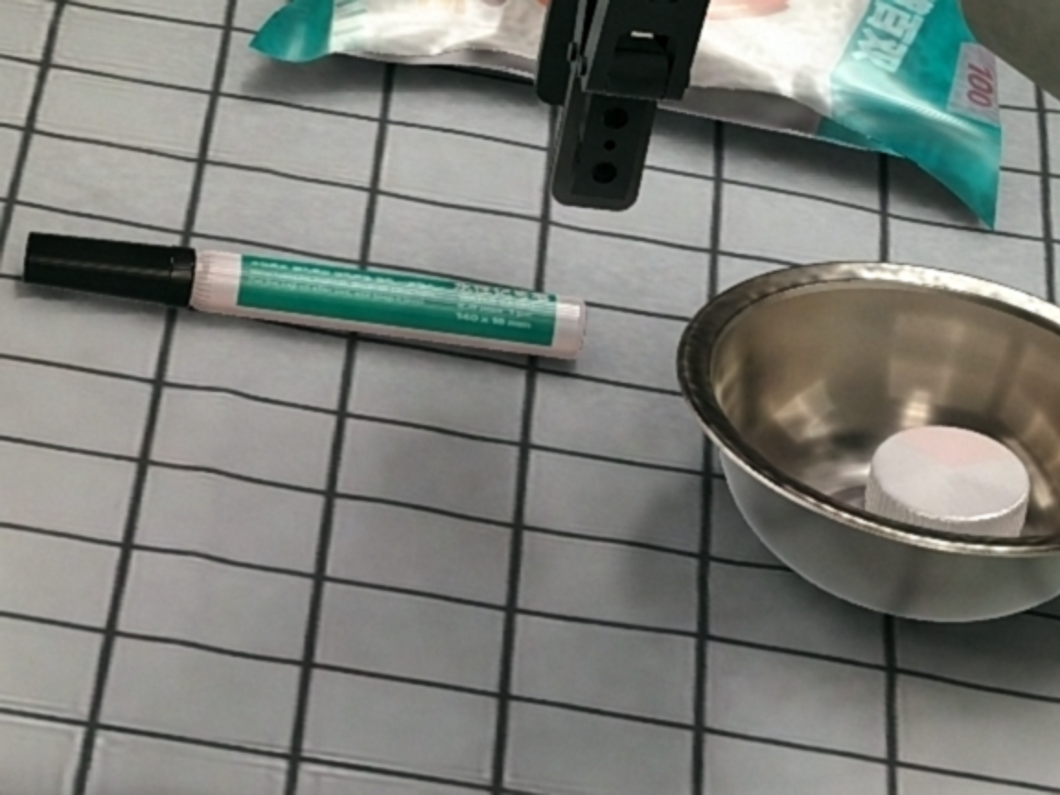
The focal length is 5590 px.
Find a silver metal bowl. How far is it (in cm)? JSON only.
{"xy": [773, 391], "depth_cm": 145.2}
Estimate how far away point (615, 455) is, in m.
1.45
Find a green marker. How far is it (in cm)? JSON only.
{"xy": [394, 299], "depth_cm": 146.6}
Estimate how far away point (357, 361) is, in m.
1.46
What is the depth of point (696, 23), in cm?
134.2
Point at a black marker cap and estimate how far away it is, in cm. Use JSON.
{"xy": [153, 278], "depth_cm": 145.7}
